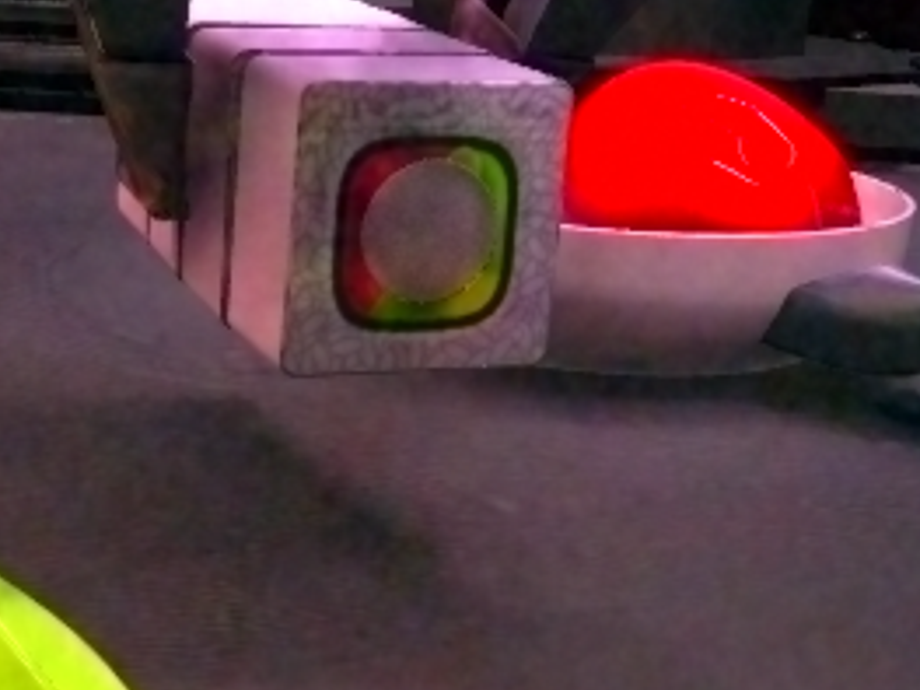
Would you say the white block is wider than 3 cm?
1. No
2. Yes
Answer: 2
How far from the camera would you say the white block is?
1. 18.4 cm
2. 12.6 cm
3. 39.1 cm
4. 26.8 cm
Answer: 4
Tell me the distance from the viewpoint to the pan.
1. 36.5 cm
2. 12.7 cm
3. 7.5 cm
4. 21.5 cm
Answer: 1
